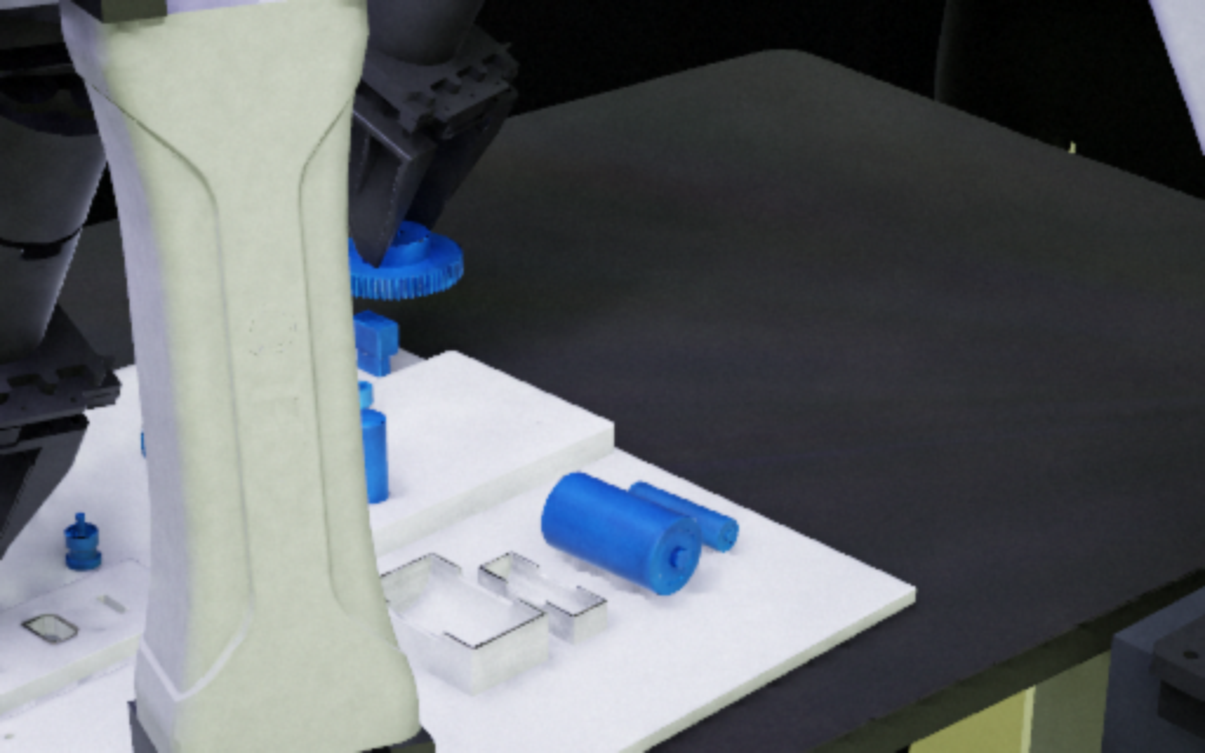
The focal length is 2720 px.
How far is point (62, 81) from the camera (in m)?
0.902
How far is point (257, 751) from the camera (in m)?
0.683
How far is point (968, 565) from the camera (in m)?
1.113
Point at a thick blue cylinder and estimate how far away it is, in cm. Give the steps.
Pixel: (615, 523)
Edge pixels: (546, 500), (696, 565)
Size in the image = √((696 - 546)² + (565 - 500)²) = 163 px
Real size ≈ 6.5 cm
Depth = focal length × real size / size in the image = 2720 × 6.5 / 163 = 108.5 cm
